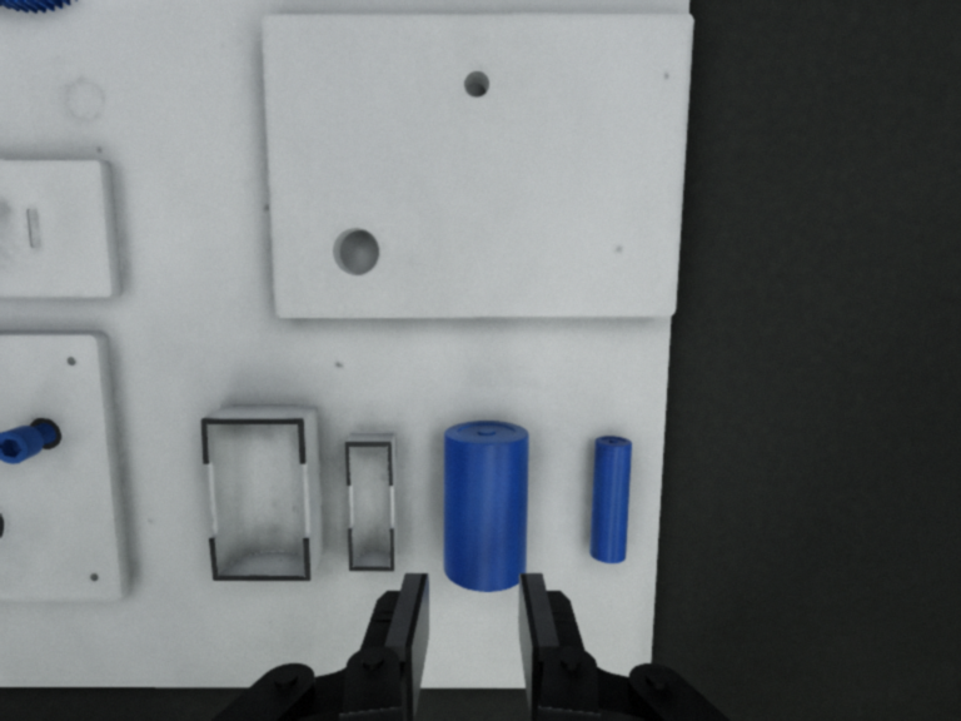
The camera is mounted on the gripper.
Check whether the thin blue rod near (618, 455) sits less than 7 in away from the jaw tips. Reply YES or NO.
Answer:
YES
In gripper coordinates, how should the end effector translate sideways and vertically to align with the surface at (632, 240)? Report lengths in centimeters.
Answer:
5.8 cm to the right, 10.9 cm up
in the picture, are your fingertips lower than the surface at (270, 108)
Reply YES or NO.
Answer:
YES
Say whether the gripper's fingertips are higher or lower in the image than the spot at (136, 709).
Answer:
higher
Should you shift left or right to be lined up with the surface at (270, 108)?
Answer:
left
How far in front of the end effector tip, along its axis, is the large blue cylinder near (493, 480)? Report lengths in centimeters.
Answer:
4.6 cm
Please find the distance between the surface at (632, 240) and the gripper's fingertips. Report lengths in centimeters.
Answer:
14.0 cm
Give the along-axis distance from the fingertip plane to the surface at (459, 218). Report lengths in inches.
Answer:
2.6 in
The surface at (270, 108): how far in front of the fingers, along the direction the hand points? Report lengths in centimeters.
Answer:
6.6 cm
